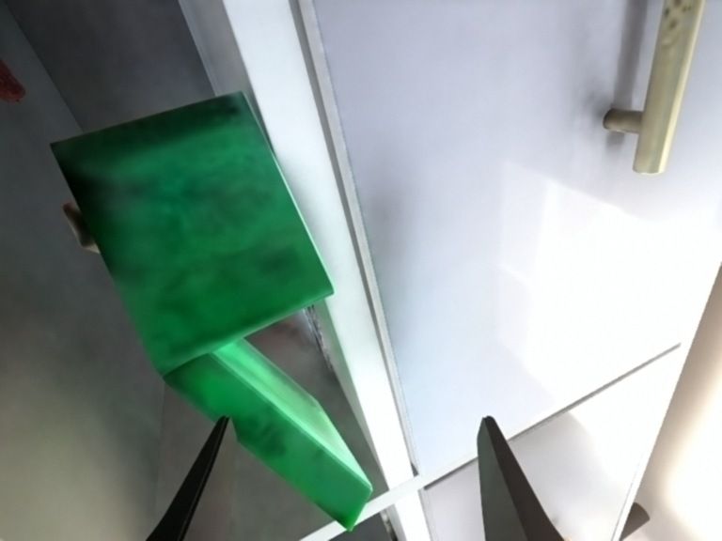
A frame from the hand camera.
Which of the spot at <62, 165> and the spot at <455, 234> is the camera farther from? spot at <455, 234>
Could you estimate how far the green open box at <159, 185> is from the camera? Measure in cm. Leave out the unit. 12.2
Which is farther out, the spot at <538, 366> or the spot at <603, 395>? spot at <603, 395>
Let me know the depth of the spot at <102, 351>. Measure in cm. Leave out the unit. 30.8
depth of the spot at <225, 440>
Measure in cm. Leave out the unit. 10.4
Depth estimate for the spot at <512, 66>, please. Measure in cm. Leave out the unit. 14.8
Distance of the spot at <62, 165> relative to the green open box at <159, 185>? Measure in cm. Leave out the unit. 2.7
